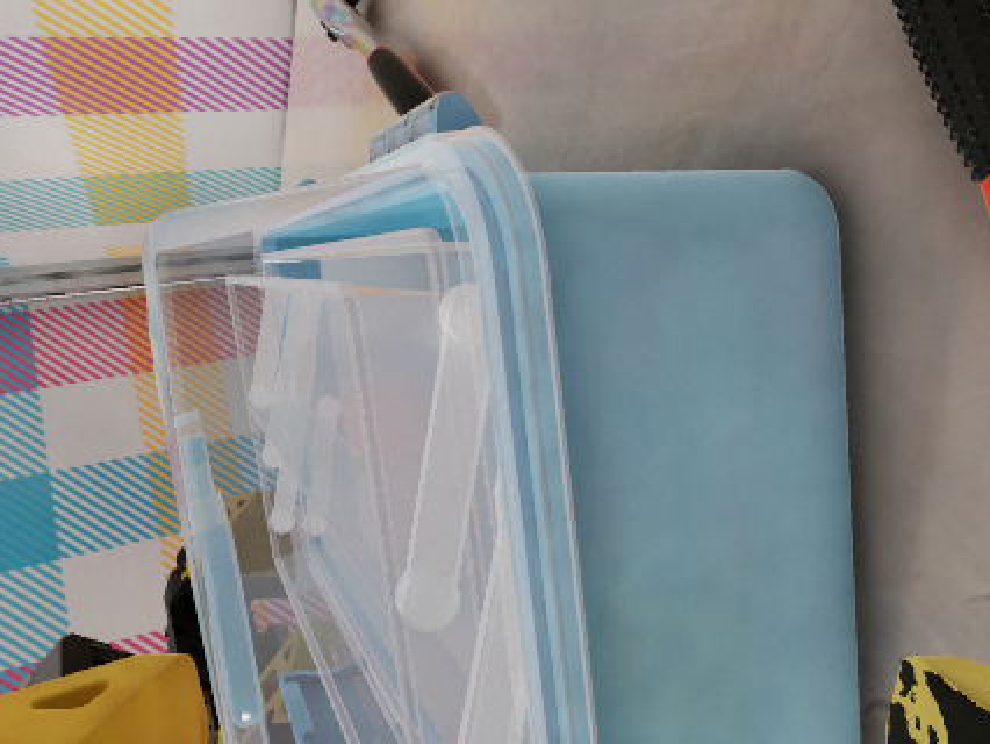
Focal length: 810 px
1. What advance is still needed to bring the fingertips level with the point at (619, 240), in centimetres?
5.5 cm
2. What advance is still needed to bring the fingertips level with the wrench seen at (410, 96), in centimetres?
25.8 cm
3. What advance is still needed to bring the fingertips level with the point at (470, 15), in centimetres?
24.4 cm
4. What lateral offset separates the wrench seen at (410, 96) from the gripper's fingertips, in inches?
1.8 in to the left
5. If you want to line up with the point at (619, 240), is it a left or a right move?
right
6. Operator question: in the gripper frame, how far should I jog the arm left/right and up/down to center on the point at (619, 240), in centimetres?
1.2 cm to the right / 3.8 cm up
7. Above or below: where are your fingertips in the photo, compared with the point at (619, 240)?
below
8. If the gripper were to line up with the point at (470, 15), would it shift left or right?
left
